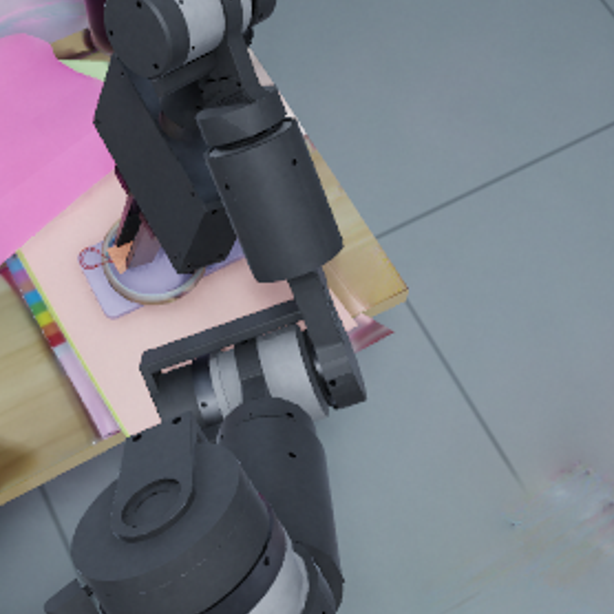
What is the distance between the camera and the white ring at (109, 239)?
1067 millimetres
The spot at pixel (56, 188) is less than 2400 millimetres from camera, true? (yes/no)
Yes
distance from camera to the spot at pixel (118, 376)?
1035 millimetres
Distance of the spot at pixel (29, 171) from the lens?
1106 millimetres
